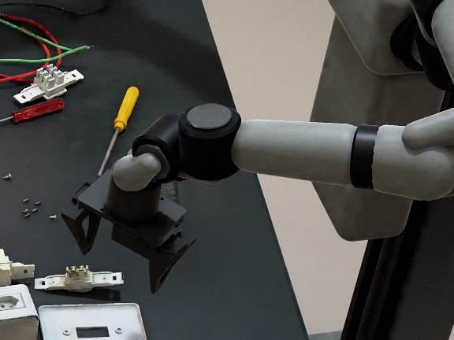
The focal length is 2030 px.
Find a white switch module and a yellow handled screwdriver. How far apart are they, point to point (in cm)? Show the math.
White switch module: at (41, 83), depth ≈ 263.8 cm
Yellow handled screwdriver: at (132, 98), depth ≈ 264.4 cm
Gap across the image ≈ 12.0 cm
Depth gap = 264.4 - 263.8 = 0.6 cm
Total distance = √(gap across the image² + depth gap²) = √(12.0² + 0.6²) = 12.0 cm
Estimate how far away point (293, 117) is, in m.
3.83
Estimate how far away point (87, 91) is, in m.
2.67
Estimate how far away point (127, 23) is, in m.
2.79
